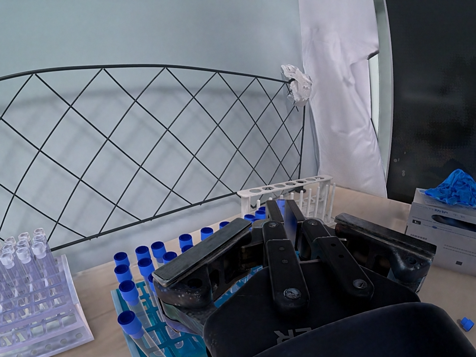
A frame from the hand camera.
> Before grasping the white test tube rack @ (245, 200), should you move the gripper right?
nope
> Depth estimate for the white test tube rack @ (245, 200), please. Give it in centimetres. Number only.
39.0
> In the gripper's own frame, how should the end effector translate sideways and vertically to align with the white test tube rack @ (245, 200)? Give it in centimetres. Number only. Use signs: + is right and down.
[-1.8, 7.4]
